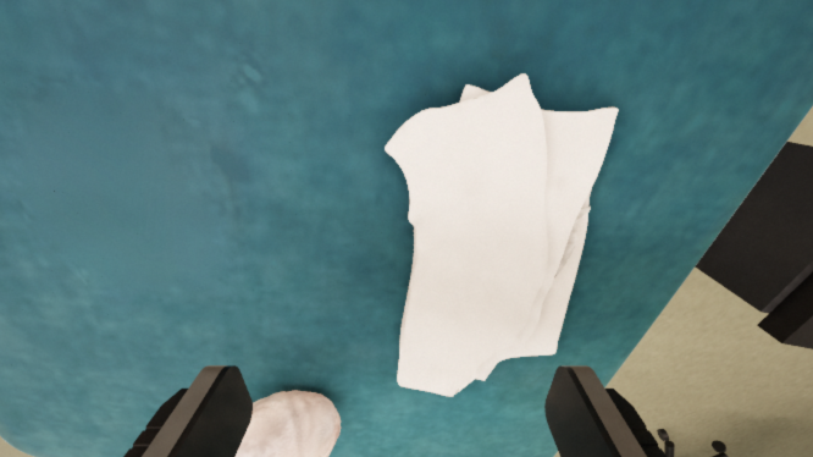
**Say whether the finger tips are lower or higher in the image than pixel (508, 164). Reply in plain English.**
In the image, the finger tips appear lower than pixel (508, 164).

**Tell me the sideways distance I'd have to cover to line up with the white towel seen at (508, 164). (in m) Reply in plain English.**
The left-right offset of the white towel seen at (508, 164) with respect to the end effector is 0.068 metres to the right.

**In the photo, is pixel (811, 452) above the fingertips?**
No.

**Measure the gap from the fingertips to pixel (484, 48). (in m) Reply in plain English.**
From the end effector fingertips to pixel (484, 48) it is 0.199 metres.

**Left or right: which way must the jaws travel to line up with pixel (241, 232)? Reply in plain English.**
The side of the gripper that pixel (241, 232) is on is the left.

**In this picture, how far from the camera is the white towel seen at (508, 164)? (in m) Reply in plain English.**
The camera depth at the white towel seen at (508, 164) is 0.210 metres.

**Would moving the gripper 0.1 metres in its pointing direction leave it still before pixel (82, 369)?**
Yes

